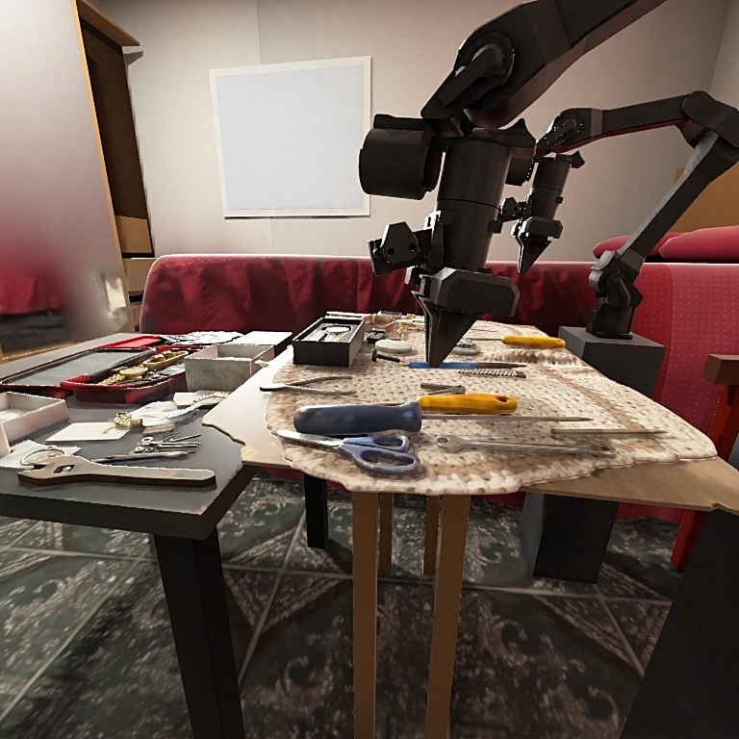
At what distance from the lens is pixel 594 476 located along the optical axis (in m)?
0.286

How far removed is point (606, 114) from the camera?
2.099 feet

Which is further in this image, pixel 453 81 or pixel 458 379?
pixel 458 379

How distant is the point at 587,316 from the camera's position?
0.886 metres

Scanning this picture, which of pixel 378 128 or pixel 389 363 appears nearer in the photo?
pixel 378 128

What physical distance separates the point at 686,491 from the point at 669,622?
0.924 feet

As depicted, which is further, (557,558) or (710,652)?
(557,558)

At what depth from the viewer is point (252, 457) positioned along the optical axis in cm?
29.4

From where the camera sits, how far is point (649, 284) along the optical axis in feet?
2.886

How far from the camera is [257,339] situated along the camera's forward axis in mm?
653

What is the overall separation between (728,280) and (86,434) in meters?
1.254

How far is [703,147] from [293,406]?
0.798 meters

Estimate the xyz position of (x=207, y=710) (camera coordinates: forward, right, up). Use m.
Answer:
(0.458, -0.197, -0.415)

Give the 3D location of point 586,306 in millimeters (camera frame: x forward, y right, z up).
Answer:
(890, 512, 149)

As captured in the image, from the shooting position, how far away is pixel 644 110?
24.63 inches

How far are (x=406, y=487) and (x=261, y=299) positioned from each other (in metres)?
0.862

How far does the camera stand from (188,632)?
422 mm
